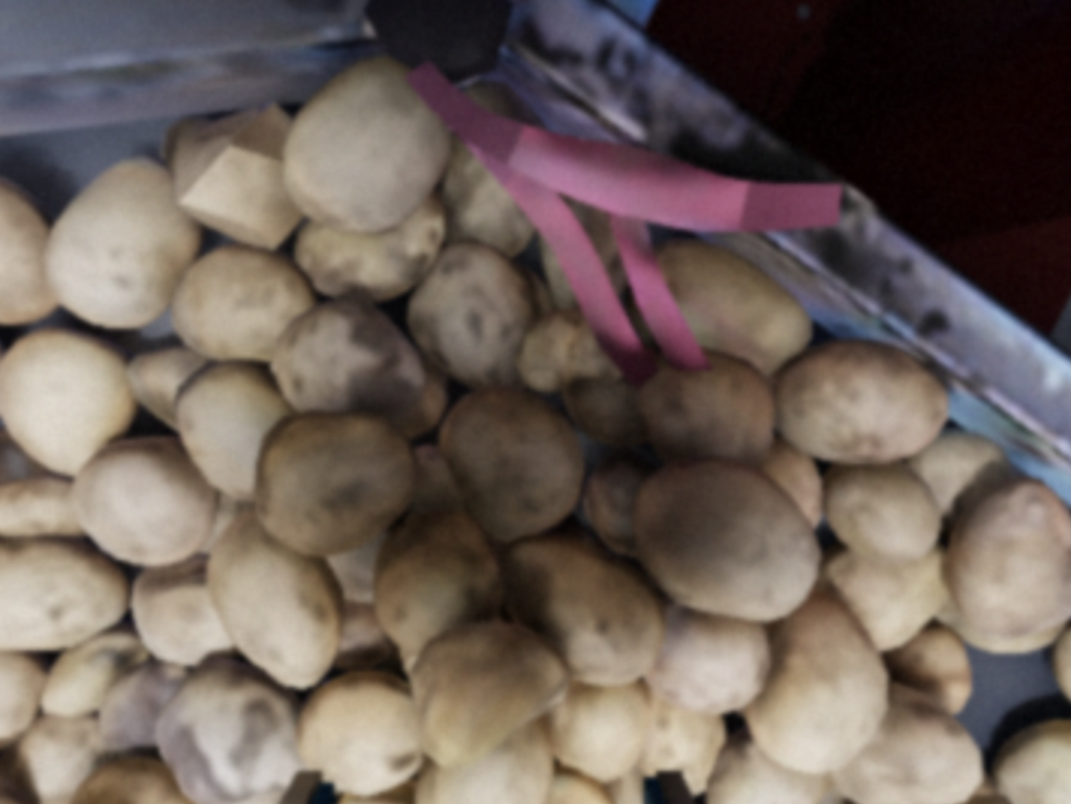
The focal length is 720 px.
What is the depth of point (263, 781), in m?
0.241
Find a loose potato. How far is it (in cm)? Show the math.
Pixel: (479, 682)
Edges: (421, 723), (542, 635)
Apparent size = √((542 − 421)² + (723 − 635)²) = 150 px
Actual size ≈ 4.2 cm
Depth = focal length × actual size / apparent size = 720 × 4.2 / 150 = 20.2 cm
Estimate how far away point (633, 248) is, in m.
0.213
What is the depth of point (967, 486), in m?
0.266
